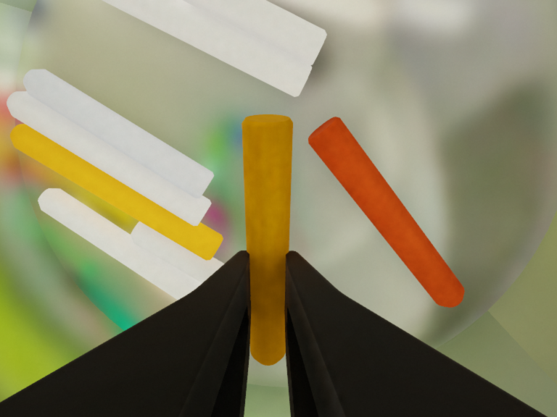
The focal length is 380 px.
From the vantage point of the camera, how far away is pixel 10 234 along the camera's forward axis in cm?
11.2

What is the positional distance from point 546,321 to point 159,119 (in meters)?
0.128

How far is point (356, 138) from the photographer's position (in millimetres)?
112

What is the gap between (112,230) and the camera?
0.118 meters

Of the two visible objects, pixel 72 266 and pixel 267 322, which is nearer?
pixel 267 322

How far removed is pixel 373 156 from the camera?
113mm

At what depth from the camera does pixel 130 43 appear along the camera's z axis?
104mm

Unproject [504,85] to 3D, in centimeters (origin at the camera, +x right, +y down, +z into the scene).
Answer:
(6.3, -3.4, 10.6)

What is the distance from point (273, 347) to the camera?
10.0 centimetres

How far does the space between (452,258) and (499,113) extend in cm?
4.7

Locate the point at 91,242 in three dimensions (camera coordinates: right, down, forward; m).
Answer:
(-0.059, 0.011, 0.117)

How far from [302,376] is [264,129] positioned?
0.052m

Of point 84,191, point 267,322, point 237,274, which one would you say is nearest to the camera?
point 237,274

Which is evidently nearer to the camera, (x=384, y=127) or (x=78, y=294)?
(x=384, y=127)

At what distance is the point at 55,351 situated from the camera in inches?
4.44

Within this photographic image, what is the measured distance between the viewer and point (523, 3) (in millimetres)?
98

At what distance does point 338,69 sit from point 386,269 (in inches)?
2.61
